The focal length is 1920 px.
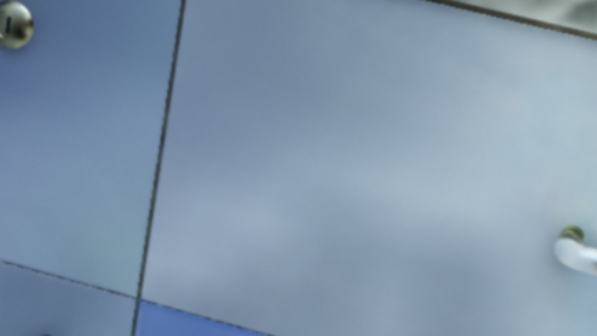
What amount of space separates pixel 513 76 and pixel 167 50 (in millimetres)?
158

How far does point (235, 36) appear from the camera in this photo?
0.858m

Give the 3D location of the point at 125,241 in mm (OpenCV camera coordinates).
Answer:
(-81, 34, 900)

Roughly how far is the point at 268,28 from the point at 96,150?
0.343 feet

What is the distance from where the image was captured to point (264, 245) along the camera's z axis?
2.886 feet

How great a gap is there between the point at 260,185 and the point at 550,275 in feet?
0.451

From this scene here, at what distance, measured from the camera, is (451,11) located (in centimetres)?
82.7

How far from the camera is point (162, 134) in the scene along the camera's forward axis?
2.895ft

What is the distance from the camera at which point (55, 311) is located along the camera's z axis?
3.018 feet

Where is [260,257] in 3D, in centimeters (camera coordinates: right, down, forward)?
(-1.7, 4.1, 88.2)

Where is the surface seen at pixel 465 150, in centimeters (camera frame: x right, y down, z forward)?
(7.3, -0.8, 84.1)

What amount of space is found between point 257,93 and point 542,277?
15.1 centimetres

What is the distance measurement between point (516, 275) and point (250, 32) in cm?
16.0

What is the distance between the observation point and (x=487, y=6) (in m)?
0.817

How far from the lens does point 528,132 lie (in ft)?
2.724

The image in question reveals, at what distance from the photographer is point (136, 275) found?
0.903m

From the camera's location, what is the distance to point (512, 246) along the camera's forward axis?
33.30 inches

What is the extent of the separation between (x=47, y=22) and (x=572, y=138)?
246mm
